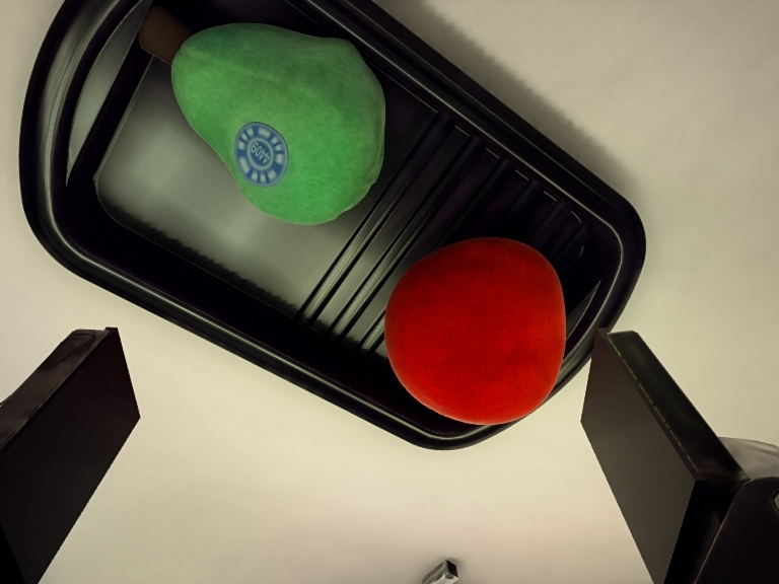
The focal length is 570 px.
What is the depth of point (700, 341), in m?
0.308
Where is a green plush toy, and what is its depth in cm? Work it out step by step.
Pixel: (306, 167)
Edge pixels: (207, 142), (341, 39)
Apparent span = √((341 − 207)² + (142 − 39)²) = 169 px
Actual span ≈ 5.9 cm
Distance = focal length × actual span / apparent span = 570 × 5.9 / 169 = 19.9 cm
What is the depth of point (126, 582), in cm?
35.4
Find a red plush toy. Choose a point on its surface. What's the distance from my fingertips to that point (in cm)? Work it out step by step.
Where the fingertips would meet: at (359, 336), depth ≈ 11.8 cm
Red plush toy: at (461, 341), depth ≈ 20.9 cm
Ahead = object depth − fingertip depth = 20.9 − 11.8 = 9.1 cm
Right of the fingertips ≈ 3.2 cm
Down from the fingertips ≈ 0.9 cm
Distance = √(ahead² + right² + down²) = √(9.1² + 3.2² + 0.9²) = 9.7 cm
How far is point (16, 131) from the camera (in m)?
0.235
